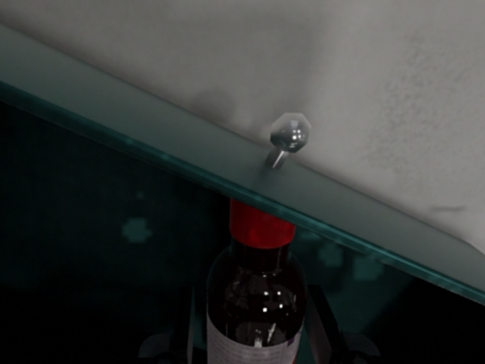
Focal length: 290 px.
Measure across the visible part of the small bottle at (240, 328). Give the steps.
Actual size ~ 4.0 cm
Opposite edges: (206, 325), (300, 335)
Size in pixels = sqrt((300 - 206)**2 + (335 - 325)**2) = 95 px
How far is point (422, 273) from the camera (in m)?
0.08
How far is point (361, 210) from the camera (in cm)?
10.2
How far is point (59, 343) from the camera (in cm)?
14.6
